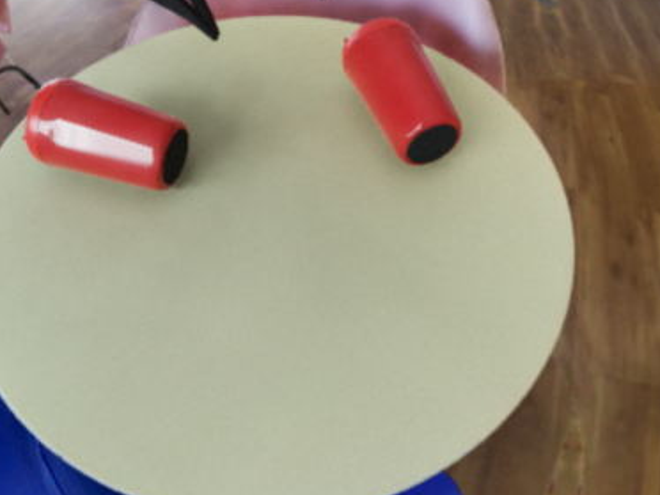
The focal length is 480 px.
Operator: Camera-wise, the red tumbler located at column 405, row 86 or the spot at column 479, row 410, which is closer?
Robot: the spot at column 479, row 410
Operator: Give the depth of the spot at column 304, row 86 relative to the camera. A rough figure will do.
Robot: approximately 51 centimeters
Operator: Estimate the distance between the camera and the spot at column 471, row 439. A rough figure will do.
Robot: approximately 31 centimeters
